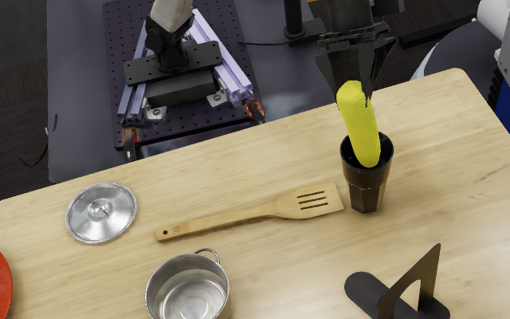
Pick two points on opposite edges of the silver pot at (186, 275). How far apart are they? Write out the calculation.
Real span ≈ 11.7 cm
Edges: (147, 283), (228, 283)
Apparent span = 228 − 147 = 81 px
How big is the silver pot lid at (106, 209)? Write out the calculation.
Real span ≈ 12.1 cm
Edges: (67, 229), (134, 195)
Apparent span = √((134 − 67)² + (229 − 195)²) = 75 px
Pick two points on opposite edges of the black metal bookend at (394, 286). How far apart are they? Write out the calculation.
Real span ≈ 13.1 cm
Edges: (345, 293), (435, 282)
Apparent span = √((435 − 345)² + (293 − 282)²) = 91 px
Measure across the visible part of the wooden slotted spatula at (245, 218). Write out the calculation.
Real span ≈ 29.8 cm
Edges: (157, 240), (339, 195)
Apparent span = √((339 − 157)² + (240 − 195)²) = 187 px
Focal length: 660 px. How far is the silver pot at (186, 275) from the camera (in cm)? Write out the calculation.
Distance = focal length × real span ÷ apparent span = 660 × 11.7 ÷ 81 = 95.3 cm
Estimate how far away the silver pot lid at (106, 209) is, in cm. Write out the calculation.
Distance = focal length × real span ÷ apparent span = 660 × 12.1 ÷ 75 = 106.5 cm
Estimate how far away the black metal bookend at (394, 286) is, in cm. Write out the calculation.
Distance = focal length × real span ÷ apparent span = 660 × 13.1 ÷ 91 = 95.0 cm
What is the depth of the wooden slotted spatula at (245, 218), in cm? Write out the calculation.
Distance = focal length × real span ÷ apparent span = 660 × 29.8 ÷ 187 = 105.2 cm
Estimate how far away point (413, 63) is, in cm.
236.9
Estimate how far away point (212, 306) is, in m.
0.97
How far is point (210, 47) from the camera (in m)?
1.36
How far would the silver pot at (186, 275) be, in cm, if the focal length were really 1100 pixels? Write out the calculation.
Distance = focal length × real span ÷ apparent span = 1100 × 11.7 ÷ 81 = 158.9 cm
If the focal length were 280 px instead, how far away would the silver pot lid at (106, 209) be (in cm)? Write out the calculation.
Distance = focal length × real span ÷ apparent span = 280 × 12.1 ÷ 75 = 45.2 cm
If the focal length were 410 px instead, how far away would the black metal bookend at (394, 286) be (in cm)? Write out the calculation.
Distance = focal length × real span ÷ apparent span = 410 × 13.1 ÷ 91 = 59.0 cm
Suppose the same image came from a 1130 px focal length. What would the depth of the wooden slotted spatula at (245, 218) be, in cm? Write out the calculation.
Distance = focal length × real span ÷ apparent span = 1130 × 29.8 ÷ 187 = 180.1 cm
